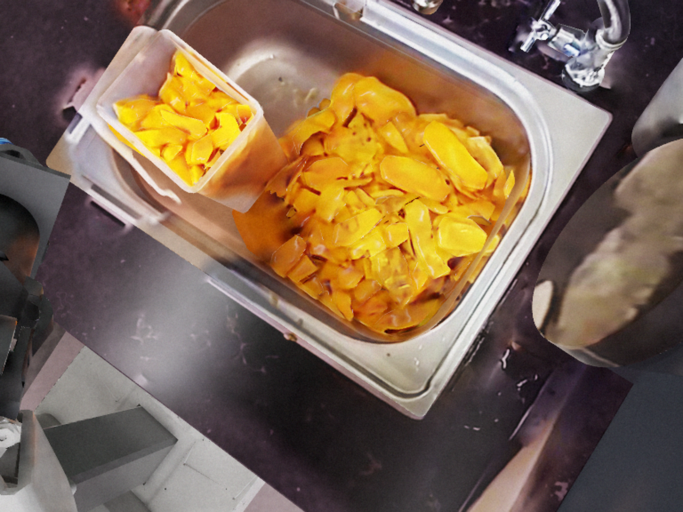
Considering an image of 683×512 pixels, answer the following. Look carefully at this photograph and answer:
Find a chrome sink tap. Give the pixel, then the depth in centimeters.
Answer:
[591, 59], 51.1 centimeters

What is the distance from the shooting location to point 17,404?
0.778 feet

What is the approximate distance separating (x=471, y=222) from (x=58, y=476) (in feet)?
1.543

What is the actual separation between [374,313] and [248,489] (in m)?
0.688

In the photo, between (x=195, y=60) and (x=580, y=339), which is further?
(x=195, y=60)

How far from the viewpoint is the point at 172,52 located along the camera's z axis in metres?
0.625

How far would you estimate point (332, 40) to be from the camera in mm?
679

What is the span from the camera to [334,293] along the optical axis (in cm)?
66.9

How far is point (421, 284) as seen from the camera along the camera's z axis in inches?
24.89

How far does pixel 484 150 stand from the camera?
679mm

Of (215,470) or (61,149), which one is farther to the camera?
(215,470)

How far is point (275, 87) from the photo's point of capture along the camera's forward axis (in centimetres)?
78.5

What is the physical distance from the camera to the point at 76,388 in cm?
124.9

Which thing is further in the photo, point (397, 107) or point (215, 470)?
point (215, 470)

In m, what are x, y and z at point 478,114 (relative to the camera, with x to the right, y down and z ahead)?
(0.156, -0.161, 0.629)

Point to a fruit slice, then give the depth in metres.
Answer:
[451,154], 0.676 metres

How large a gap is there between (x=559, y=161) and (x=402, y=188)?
0.591 ft

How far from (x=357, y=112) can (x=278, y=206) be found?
0.168m

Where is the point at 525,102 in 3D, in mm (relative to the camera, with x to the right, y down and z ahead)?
(194, -162, 583)
